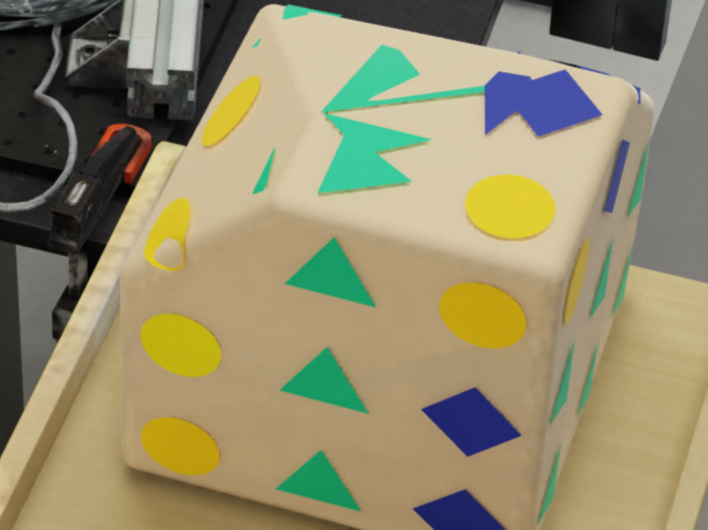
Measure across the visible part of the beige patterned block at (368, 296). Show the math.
Real size ≈ 20.4 cm
Endpoints: (310, 515), (438, 36)
Size in the image = √((438 − 310)² + (515 − 36)²) = 496 px
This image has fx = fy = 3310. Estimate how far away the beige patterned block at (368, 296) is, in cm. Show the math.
Distance from the camera = focal length × real size ÷ size in the image = 3310 × 20.4 ÷ 496 = 136.1 cm
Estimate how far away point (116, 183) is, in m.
1.915
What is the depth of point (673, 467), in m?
1.399
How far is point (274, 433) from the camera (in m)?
1.339
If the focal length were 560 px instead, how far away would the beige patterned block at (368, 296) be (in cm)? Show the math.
Distance from the camera = focal length × real size ÷ size in the image = 560 × 20.4 ÷ 496 = 23.0 cm
